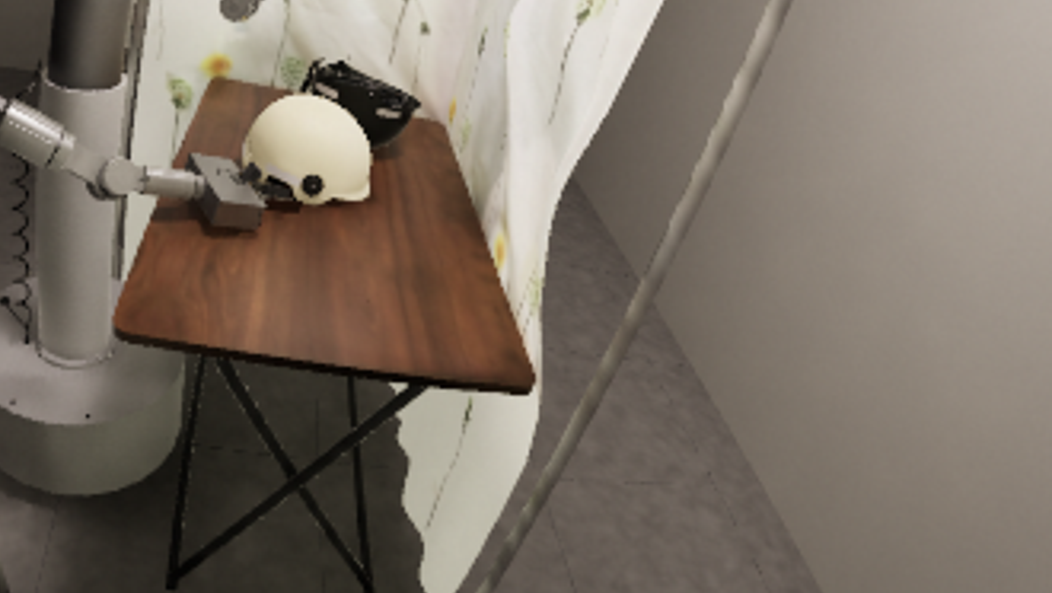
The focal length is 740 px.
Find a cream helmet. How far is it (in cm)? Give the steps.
Pixel: (317, 135)
Edges: (243, 149), (369, 149)
Size in the image = 369 - 243 = 126 px
Physical size ≈ 23.4 cm
Distance from the camera = focal length × physical size / size in the image = 740 × 23.4 / 126 = 137.4 cm
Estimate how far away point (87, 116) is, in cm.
110.8
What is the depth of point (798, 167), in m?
2.286
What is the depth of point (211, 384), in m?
1.840
